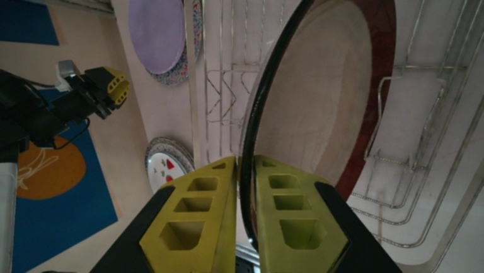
How far is it, along the gripper's heading, from the fingertips to the silver wire dish rack at 475,15?
134mm
Sideways move to line up with the silver wire dish rack at 475,15, please.
right 209mm
